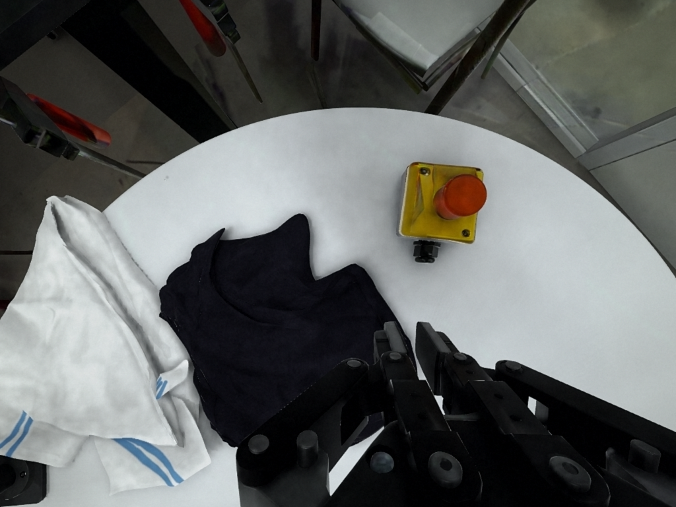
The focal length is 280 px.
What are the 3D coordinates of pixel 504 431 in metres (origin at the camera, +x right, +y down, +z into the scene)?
(0.043, 0.046, 0.072)

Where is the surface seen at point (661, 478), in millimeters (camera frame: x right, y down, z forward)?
(81, 57, 69)

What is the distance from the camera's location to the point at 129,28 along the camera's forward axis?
30.7 centimetres

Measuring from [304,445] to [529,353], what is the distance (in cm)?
35.6

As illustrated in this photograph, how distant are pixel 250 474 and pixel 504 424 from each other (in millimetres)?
66

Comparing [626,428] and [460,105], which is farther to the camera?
[460,105]

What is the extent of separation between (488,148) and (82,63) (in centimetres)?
148.5

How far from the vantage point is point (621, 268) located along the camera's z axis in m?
0.33

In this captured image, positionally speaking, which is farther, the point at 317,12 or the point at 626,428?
the point at 317,12

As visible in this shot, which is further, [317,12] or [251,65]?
[251,65]

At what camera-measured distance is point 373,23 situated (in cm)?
64.4

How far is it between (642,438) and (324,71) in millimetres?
1237

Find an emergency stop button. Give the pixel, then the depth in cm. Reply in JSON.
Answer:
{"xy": [425, 201], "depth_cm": 27.5}

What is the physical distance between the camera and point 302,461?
7.4cm

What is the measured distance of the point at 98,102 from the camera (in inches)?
41.27

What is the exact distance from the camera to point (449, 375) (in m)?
0.11

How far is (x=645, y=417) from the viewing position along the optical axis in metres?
0.33

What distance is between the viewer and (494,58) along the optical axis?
3.015ft
